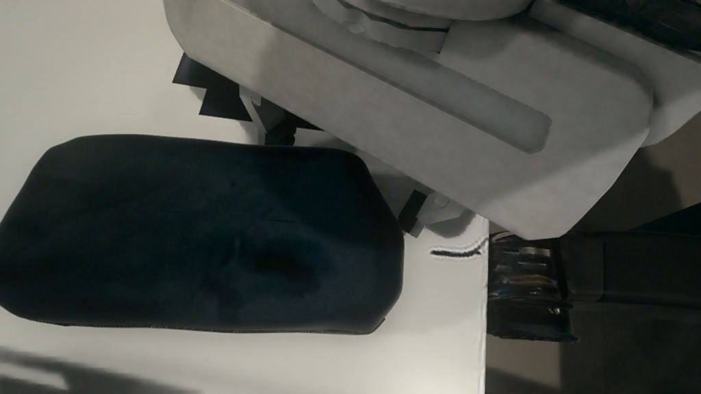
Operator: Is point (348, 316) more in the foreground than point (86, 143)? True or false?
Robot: True.
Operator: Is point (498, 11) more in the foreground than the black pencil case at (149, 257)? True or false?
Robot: True.
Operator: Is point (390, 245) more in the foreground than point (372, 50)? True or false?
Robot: False.
